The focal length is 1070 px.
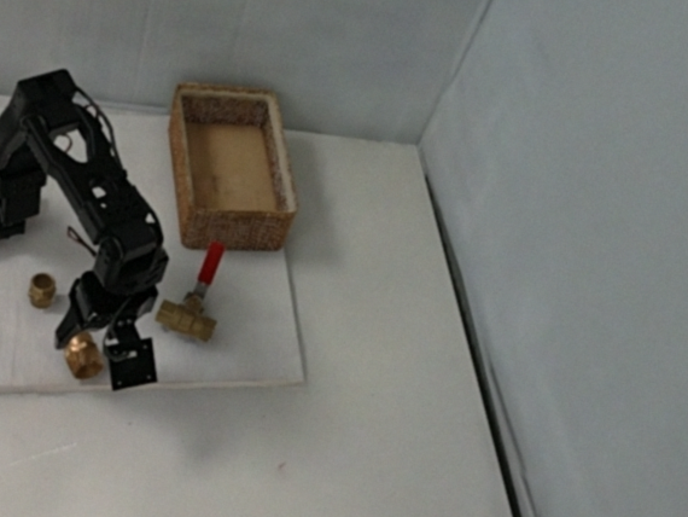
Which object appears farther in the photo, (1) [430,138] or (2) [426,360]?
(1) [430,138]

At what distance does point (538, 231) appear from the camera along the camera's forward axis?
3.681 ft

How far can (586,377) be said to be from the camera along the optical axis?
1027 millimetres

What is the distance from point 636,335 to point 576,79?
0.898 feet

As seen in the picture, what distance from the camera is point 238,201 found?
1.259 meters

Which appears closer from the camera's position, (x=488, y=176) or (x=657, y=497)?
(x=657, y=497)

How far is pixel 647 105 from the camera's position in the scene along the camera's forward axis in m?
0.948

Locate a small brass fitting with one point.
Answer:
(39, 282)

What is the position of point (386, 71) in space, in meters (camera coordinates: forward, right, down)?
(1.323, 0.053, -0.232)

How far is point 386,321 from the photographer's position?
4.019 ft

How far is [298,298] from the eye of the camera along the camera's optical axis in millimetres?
1213

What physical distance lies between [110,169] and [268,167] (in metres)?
0.387

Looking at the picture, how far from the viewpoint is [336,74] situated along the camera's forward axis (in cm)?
131.8

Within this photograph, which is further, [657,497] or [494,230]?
[494,230]

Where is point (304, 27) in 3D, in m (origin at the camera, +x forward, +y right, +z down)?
(1.256, -0.046, -0.272)

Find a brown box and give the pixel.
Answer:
(255,174)

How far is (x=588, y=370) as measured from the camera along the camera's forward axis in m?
1.024

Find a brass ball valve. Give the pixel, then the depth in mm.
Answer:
(205, 327), 1109 mm

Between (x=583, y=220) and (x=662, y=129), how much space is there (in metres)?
0.144

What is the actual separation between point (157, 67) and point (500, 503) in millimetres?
642
